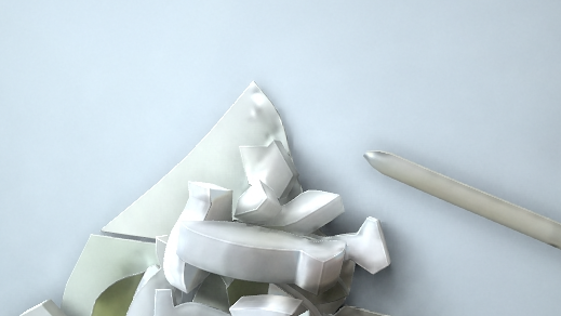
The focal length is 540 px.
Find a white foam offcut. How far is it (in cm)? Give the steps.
Position in the image: (293, 258)
Endpoints: (177, 241), (340, 270)
Span in the image = sqrt((340 - 177)^2 + (270 - 241)^2) = 166 px
Physical span ≈ 5.9 cm
Distance from the camera = focal length * physical span / span in the image = 540 * 5.9 / 166 = 19.2 cm
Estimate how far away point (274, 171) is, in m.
0.213
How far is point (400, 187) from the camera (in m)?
0.219
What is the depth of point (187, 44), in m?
0.238
